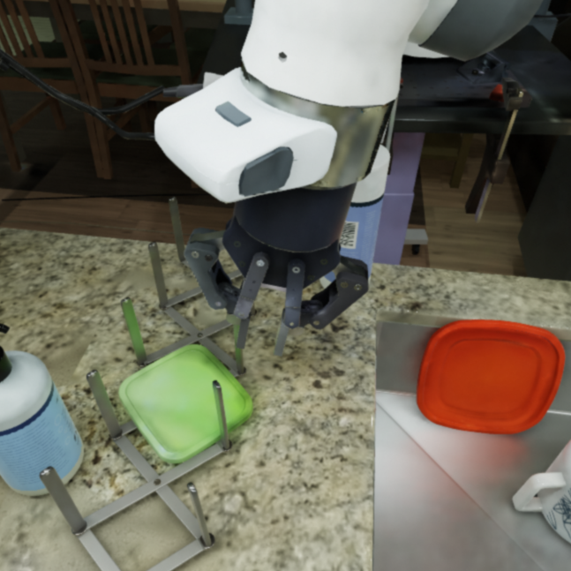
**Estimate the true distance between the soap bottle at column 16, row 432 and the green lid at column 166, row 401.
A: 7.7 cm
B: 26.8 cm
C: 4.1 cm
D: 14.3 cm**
D

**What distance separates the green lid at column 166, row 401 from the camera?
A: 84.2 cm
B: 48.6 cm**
B

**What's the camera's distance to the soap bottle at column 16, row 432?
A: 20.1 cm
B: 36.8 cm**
B

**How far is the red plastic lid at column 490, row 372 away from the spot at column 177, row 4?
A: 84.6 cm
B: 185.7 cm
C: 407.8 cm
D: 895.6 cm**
B

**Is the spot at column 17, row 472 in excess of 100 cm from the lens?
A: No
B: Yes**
A

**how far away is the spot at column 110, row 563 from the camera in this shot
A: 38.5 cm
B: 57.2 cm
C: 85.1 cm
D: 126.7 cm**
A

